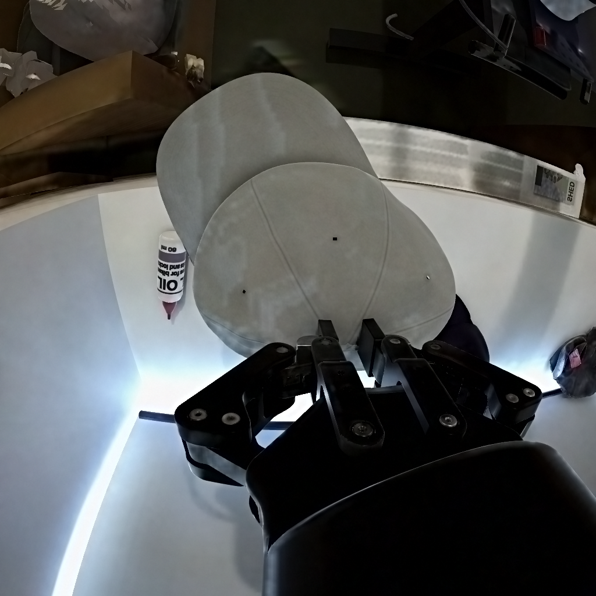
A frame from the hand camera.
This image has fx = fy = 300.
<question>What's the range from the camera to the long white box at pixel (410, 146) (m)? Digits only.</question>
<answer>0.494</answer>
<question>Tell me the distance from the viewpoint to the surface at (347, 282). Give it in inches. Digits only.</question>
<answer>5.9</answer>
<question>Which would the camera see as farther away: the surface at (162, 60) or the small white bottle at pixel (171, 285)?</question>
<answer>surface at (162, 60)</answer>
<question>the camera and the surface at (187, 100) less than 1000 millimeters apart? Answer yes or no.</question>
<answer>yes</answer>
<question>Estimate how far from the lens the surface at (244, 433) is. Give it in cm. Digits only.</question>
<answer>7.5</answer>
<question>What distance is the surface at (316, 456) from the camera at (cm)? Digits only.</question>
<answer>6.8</answer>
